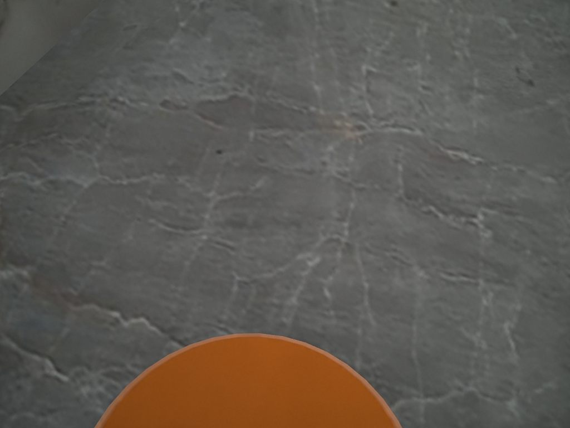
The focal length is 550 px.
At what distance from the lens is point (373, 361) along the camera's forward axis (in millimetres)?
157

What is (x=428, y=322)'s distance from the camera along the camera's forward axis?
0.539 feet

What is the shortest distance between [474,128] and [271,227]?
0.088 meters

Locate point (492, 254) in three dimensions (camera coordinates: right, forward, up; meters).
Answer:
(0.067, 0.177, -0.013)

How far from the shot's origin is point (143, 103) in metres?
0.208

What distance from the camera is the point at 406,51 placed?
22.8cm

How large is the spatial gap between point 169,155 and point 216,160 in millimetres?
17

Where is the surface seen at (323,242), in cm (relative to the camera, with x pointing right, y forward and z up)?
(1.2, 17.8, -0.9)

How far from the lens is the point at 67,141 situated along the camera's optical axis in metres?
0.197

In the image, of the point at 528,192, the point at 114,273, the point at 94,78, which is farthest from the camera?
the point at 94,78

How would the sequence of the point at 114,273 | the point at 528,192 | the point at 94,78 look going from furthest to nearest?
1. the point at 94,78
2. the point at 528,192
3. the point at 114,273

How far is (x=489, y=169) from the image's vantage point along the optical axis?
0.196 metres

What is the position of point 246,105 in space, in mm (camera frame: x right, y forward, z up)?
(-15, 209, 42)

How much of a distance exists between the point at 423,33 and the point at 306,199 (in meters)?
0.101

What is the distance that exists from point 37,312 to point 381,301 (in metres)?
0.103

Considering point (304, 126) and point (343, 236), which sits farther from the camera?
point (304, 126)

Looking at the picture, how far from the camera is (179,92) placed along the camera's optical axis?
0.693ft

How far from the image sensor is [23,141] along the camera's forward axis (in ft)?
0.644

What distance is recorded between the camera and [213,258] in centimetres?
17.3

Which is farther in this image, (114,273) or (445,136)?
(445,136)

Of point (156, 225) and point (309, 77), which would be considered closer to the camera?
point (156, 225)

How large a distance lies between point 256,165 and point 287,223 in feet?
0.086

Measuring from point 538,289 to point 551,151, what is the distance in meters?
0.059
